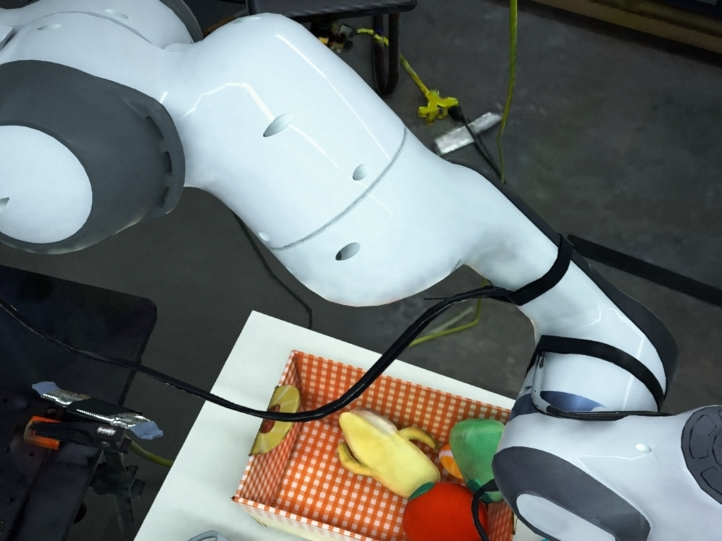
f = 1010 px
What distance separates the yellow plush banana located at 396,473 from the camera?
103.2 centimeters

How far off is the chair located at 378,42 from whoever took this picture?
261.4 centimeters

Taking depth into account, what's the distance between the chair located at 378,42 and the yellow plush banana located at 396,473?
176.9 centimeters

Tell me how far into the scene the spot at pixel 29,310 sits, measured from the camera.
113.7 centimeters

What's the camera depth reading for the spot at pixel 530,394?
69.9 centimeters

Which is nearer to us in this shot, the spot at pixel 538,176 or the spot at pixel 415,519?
the spot at pixel 415,519

